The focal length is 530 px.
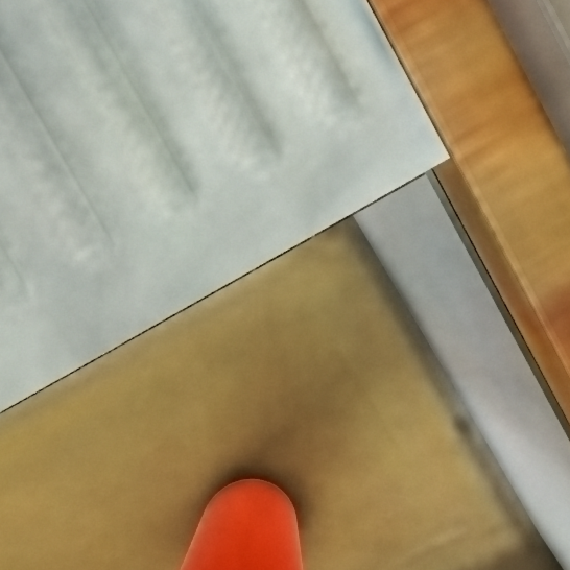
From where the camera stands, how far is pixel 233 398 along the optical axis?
0.192 meters

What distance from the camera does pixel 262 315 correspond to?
19.5cm

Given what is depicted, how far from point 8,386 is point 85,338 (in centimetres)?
1.7

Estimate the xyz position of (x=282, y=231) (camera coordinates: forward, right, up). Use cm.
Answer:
(10.5, -0.1, 1.1)

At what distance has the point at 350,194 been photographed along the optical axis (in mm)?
106

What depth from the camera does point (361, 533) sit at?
0.189 m

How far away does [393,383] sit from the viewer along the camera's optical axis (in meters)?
0.192

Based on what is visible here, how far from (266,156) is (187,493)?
0.133 metres

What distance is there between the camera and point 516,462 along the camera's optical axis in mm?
169

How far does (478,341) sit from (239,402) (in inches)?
3.48

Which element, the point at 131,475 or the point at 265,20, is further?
the point at 131,475

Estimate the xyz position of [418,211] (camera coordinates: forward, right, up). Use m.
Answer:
(0.135, 0.034, 0.019)

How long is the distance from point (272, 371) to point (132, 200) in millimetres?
106

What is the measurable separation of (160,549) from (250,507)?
5.4 centimetres

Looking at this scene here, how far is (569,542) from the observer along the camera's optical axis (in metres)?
0.162

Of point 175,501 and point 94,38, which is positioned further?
point 175,501

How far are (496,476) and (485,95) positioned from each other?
0.138 meters

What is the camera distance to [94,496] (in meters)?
0.189

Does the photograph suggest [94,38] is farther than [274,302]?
No

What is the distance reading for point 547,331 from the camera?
0.359ft

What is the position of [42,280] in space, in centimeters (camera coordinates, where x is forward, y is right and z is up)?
(10.1, -4.6, 0.1)
